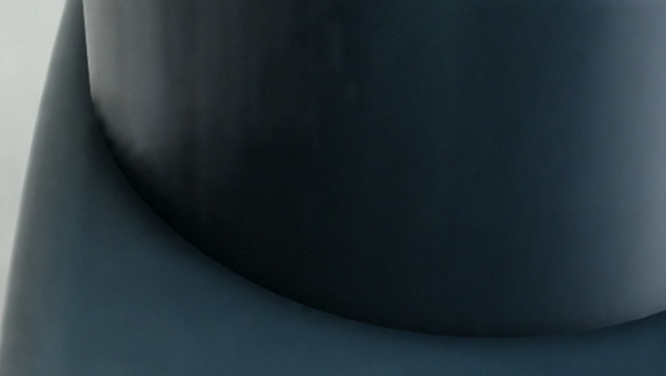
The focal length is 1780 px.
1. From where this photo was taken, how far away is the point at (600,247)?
roughly 0.063 m
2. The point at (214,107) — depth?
roughly 0.063 m
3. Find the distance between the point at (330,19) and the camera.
roughly 0.058 m
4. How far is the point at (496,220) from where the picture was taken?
roughly 0.062 m
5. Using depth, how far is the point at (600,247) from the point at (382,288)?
roughly 0.008 m
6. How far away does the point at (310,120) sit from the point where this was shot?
roughly 0.061 m
